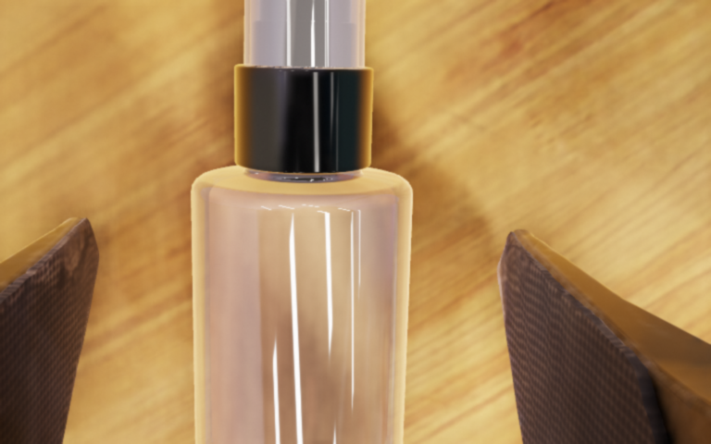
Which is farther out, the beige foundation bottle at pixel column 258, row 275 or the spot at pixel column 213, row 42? the spot at pixel column 213, row 42
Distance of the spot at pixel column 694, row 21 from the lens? ~156 millimetres
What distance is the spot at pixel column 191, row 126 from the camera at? ~156 millimetres
